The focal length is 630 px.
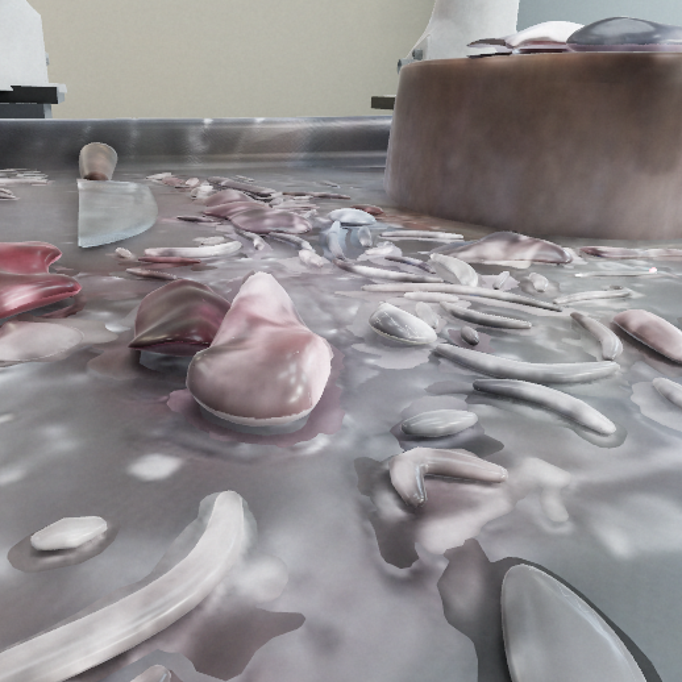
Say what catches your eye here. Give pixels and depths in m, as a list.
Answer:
- fish scrap shred (407, 506): 0.125 m
- round wooden cutting board (527, 138): 0.388 m

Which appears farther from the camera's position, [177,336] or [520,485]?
[177,336]

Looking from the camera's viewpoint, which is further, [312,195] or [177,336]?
[312,195]

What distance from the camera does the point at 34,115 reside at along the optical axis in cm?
68.1

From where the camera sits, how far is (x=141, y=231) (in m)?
0.346

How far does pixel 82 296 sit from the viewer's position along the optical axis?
23.3 cm

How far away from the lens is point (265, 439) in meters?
0.145

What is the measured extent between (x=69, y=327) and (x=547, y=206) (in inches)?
11.73

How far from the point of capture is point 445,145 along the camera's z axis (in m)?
0.425

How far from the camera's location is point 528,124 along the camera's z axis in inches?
15.15

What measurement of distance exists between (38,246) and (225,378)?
149 millimetres

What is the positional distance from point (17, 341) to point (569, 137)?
1.058 ft

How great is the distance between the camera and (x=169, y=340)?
0.167m

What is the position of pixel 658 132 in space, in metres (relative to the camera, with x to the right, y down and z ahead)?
(0.177, -0.117, 0.373)

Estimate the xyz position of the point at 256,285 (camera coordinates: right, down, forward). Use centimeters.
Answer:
(-2.7, -1.8, 19.8)

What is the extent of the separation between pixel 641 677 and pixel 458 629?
24mm

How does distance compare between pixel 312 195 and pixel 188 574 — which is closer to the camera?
pixel 188 574

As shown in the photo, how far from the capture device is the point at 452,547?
0.375ft
